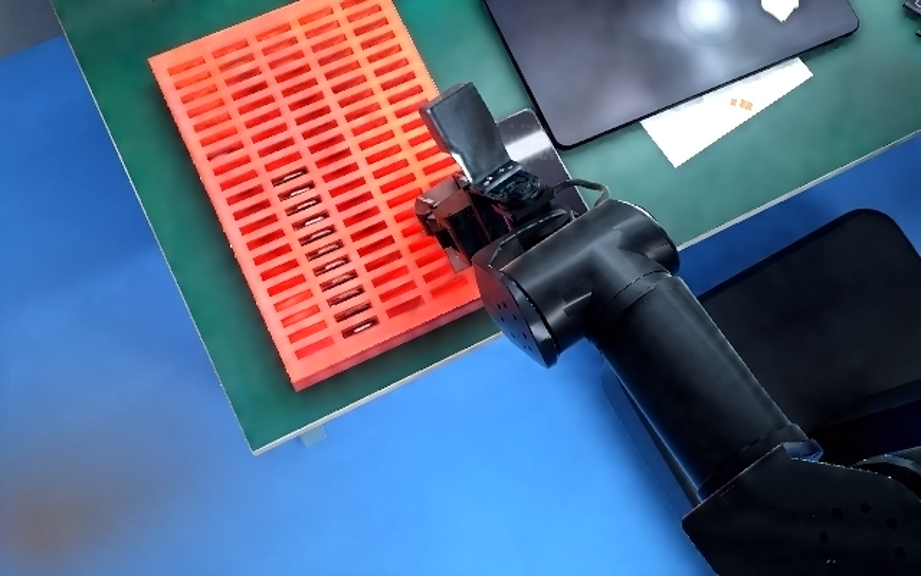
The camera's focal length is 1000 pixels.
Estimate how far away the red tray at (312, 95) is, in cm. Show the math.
Actual span ~ 37.9 cm
Edges: (265, 14), (410, 339)
Apparent span = sqrt((410 - 265)**2 + (339 - 14)**2) = 356 px
Distance = focal length * actual span / apparent span = 1000 * 37.9 / 356 = 106.5 cm
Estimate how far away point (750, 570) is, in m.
0.58
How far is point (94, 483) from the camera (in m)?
1.73
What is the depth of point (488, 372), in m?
1.83
